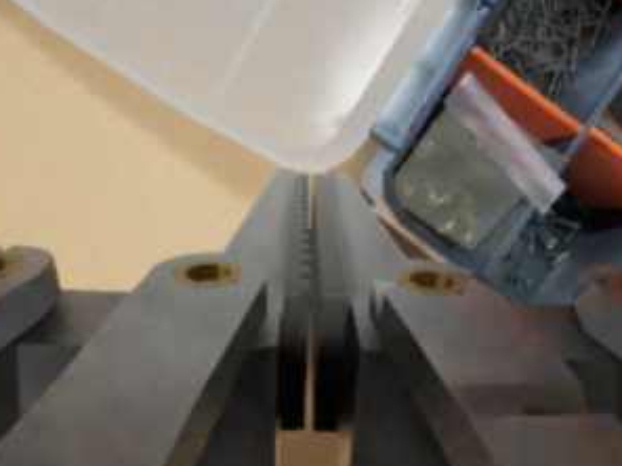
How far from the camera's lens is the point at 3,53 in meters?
0.195

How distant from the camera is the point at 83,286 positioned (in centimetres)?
20.3

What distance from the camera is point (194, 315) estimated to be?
1.42 inches

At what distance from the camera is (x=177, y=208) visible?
205mm

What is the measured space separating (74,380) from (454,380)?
2.3 centimetres

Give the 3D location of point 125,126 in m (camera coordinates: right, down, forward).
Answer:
(-0.074, -0.041, 0.201)

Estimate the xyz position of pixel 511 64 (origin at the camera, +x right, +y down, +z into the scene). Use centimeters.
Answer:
(7.3, -6.0, 18.7)

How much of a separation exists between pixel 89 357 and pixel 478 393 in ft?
0.079

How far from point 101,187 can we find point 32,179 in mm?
27

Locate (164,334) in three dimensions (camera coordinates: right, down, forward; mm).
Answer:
(-10, 7, 33)

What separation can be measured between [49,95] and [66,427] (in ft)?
0.672

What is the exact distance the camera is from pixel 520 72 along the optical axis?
0.182 metres

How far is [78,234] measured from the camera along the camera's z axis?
0.201 m

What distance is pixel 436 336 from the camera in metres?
0.035

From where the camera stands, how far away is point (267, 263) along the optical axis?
59 millimetres

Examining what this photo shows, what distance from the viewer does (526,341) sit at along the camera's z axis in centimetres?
3.5

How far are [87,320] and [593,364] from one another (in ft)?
0.146

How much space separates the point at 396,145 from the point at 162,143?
0.329ft
